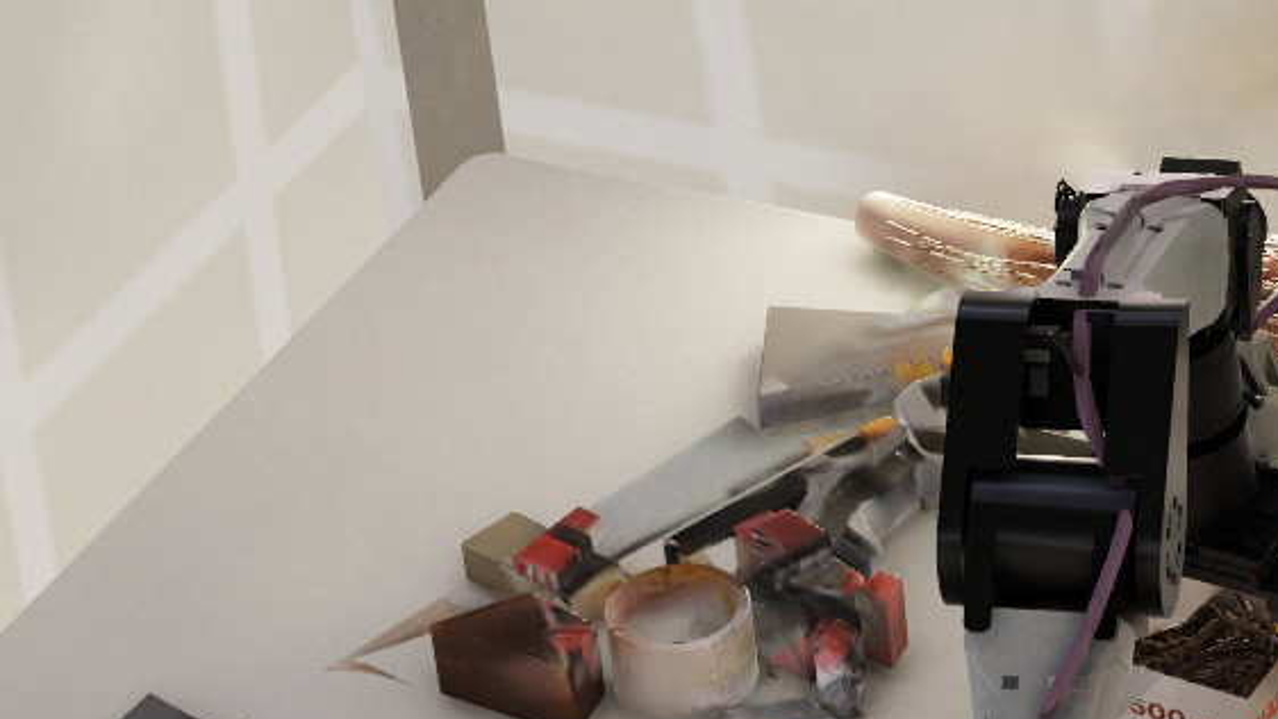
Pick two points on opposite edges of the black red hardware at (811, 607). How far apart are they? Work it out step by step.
True span ≈ 8.7 cm
Opposite edges: (754, 571), (895, 662)
Span in pixels = √((895 - 754)² + (662 - 571)²) = 168 px
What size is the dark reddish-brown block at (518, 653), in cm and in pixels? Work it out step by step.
True span ≈ 9.1 cm
Opposite edges: (430, 623), (604, 683)
Span in pixels = √((604 - 430)² + (683 - 623)²) = 184 px
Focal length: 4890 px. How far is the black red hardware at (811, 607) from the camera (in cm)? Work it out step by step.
Depth = focal length × true span / span in pixels = 4890 × 8.7 / 168 = 253.2 cm
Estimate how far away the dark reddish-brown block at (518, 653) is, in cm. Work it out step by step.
Depth = focal length × true span / span in pixels = 4890 × 9.1 / 184 = 241.8 cm
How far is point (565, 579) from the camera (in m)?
2.45
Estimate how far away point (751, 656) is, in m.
2.40
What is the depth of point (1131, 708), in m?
2.32
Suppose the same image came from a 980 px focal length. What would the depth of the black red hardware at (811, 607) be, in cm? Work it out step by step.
Depth = focal length × true span / span in pixels = 980 × 8.7 / 168 = 50.8 cm
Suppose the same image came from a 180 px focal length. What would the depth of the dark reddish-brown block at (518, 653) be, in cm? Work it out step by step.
Depth = focal length × true span / span in pixels = 180 × 9.1 / 184 = 8.9 cm
